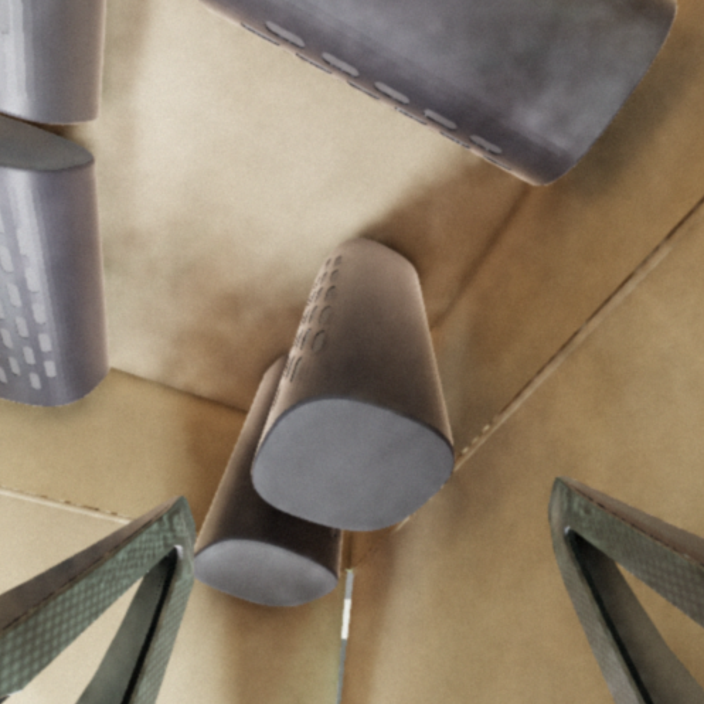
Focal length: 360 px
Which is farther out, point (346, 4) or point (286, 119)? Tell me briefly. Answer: It's point (286, 119).
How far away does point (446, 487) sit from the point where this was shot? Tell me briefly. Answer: Its depth is about 9.4 inches.
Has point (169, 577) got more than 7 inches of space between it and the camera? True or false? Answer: False
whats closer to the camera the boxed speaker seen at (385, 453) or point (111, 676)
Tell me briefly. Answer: Going with point (111, 676).
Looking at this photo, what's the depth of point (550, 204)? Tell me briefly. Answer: 9.7 inches.
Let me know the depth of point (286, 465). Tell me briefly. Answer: That's 6.8 inches.
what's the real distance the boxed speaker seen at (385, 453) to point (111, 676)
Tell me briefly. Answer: Around 4.5 inches.
